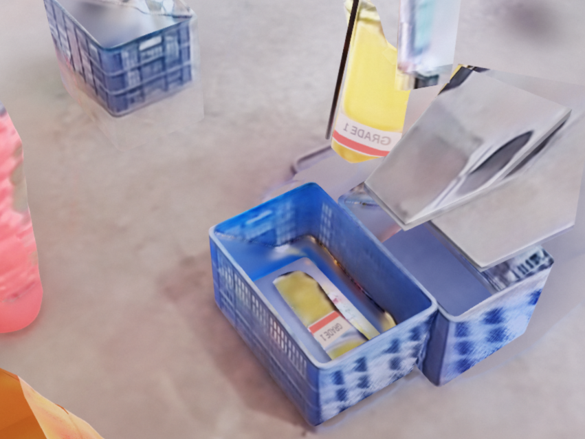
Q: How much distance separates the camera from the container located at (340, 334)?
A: 2.4 m
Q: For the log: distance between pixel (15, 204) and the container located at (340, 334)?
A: 0.9 m
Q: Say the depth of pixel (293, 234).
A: 2.6 m
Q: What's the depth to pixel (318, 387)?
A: 2.1 m
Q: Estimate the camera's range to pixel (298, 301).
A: 2.5 m
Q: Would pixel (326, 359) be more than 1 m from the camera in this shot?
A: yep
